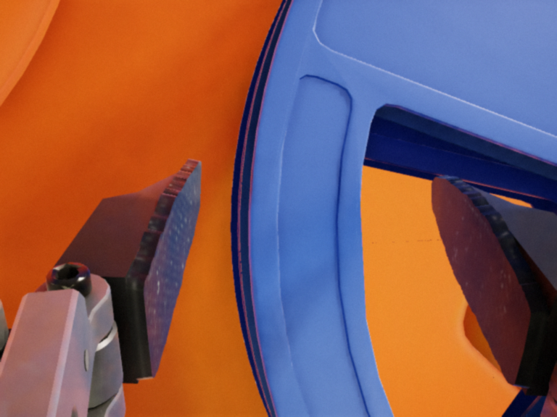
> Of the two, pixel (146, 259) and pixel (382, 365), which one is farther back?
Pixel (382, 365), by depth.
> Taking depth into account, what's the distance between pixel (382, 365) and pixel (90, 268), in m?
It's about 0.134 m.
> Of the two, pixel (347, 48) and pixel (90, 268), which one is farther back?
Pixel (347, 48) lies farther out.
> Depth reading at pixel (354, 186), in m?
0.144 m.
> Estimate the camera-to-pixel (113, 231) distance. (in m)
Estimated at 0.088 m.
